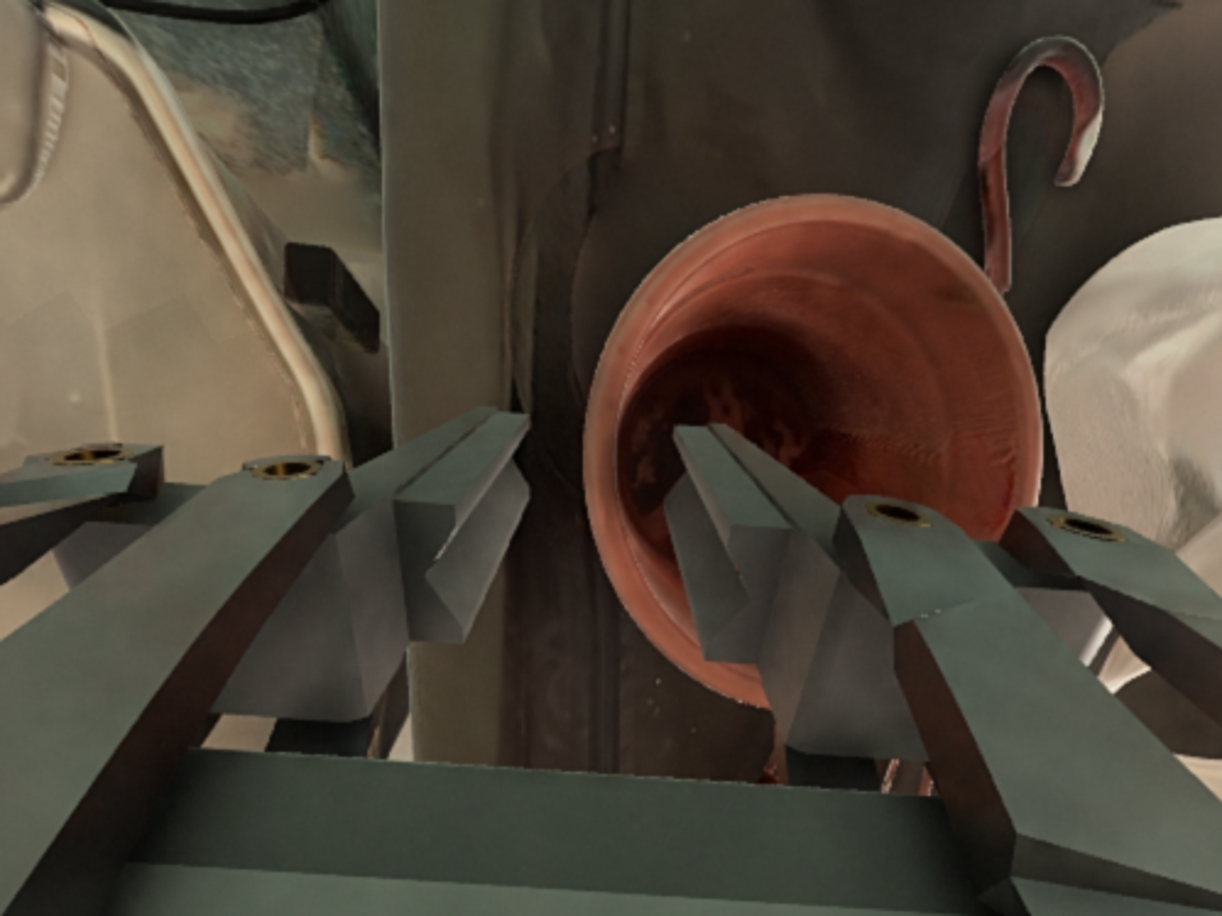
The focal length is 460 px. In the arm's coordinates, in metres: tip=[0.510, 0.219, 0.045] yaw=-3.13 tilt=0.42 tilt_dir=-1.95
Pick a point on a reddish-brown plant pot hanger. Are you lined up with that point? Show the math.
Reddish-brown plant pot hanger: at (993, 167)
Spot straight below the gripper: (575, 473)
Gap right in the image ≈ 0.155 m
Gap up in the image ≈ 0.132 m
Image right, in the arm's axes = (cos(yaw), sin(yaw)) = (cos(-3.13), sin(-3.13)) = (-1.000, -0.012)
Image up, in the arm's axes = (-sin(yaw), cos(yaw)) = (0.012, -1.000)
Move = gap right * image right + gap up * image up = 0.155 * (-1.000, -0.012) + 0.132 * (0.012, -1.000) = (-0.153, -0.134) m
New position = tip + move = (0.510, 0.219) + (-0.153, -0.134) = (0.357, 0.085) m
Length of the move = sqrt((-0.153)^2 + (-0.134)^2) = 0.203 m
Lined up (within 0.02 m)? 0.203 >= 0.02, so no
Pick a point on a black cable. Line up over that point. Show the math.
Black cable: at (202, 15)
Spot straight below the gripper: (575, 473)
Gap right in the image ≈ -0.190 m
Gap up in the image ≈ 0.218 m
Image right, in the arm's axes = (cos(yaw), sin(yaw)) = (cos(-3.13), sin(-3.13)) = (-1.000, -0.012)
Image up, in the arm's axes = (-sin(yaw), cos(yaw)) = (0.012, -1.000)
Move = gap right * image right + gap up * image up = -0.190 * (-1.000, -0.012) + 0.218 * (0.012, -1.000) = (0.193, -0.216) m
New position = tip + move = (0.510, 0.219) + (0.193, -0.216) = (0.703, 0.003) m
Length of the move = sqrt(0.193^2 + (-0.216)^2) = 0.290 m
Already lined up (within 0.02 m)? 0.290 >= 0.02, so no
